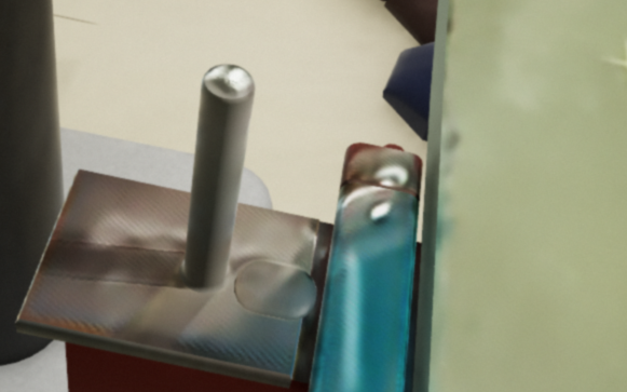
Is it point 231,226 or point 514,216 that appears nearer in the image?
point 231,226

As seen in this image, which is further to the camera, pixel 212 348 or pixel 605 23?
pixel 605 23

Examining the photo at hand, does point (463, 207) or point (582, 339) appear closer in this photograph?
point (582, 339)

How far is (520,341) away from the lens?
23.4 cm

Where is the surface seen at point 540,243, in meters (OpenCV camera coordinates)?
(0.058, 0.012, 0.254)

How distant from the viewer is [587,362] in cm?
23.3

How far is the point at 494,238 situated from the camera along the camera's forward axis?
0.253 meters

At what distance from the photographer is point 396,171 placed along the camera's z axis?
27.0cm

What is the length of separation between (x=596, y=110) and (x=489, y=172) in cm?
4.5

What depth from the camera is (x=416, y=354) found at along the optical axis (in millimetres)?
247

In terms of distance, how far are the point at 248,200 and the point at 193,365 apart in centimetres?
80.3

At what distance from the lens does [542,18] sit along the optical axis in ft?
1.023

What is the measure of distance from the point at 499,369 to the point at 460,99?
0.283ft

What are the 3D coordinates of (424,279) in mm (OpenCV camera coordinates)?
(28, 21, 255)

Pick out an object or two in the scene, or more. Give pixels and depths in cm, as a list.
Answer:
- teal bar (364, 377): 22.8 cm

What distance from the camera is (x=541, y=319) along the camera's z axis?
239mm

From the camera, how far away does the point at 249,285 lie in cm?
24.5

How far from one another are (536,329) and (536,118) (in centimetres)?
7.1
